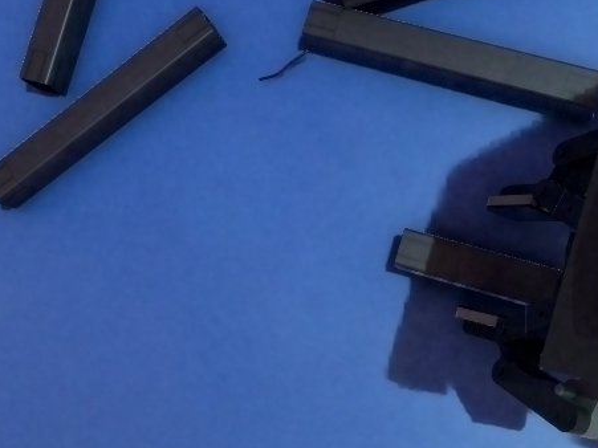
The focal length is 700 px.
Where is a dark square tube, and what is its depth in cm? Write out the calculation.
Location: (471, 260)
Endpoints: (471, 290), (482, 249)
Span in pixels = √((482 - 471)² + (290 - 249)²) = 42 px
Real span ≈ 2.3 cm
Distance = focal length · real span / span in pixels = 700 · 2.3 / 42 = 38.3 cm
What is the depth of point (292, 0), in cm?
42.4
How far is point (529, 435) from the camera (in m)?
0.376
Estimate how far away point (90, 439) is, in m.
0.421
